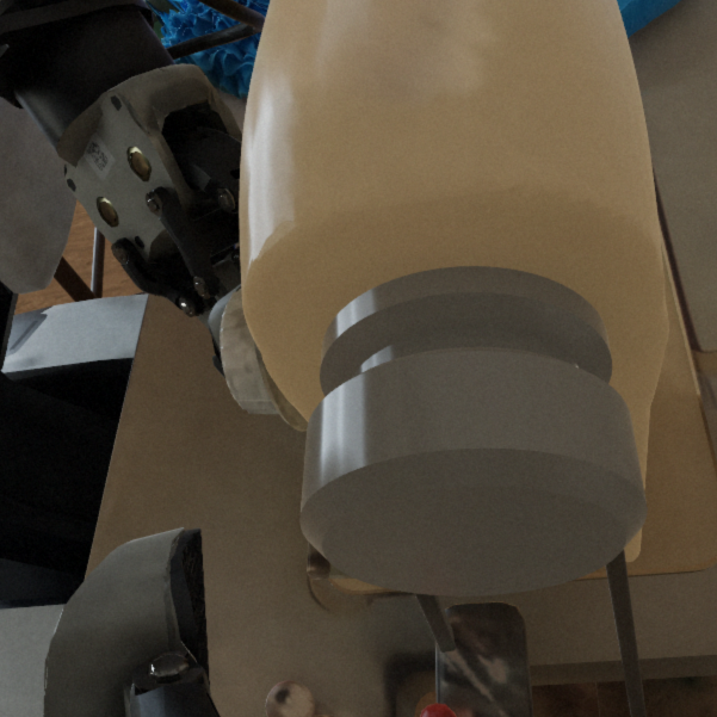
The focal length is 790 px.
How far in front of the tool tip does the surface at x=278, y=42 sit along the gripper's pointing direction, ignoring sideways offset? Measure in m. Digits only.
0.055

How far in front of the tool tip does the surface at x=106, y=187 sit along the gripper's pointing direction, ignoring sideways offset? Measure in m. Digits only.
0.160

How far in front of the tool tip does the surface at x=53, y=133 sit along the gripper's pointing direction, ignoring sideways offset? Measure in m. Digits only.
0.148

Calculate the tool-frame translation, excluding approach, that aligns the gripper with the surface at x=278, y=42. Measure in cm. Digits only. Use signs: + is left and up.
+4.3, +12.3

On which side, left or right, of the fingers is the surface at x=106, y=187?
left

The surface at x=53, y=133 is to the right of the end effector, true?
no

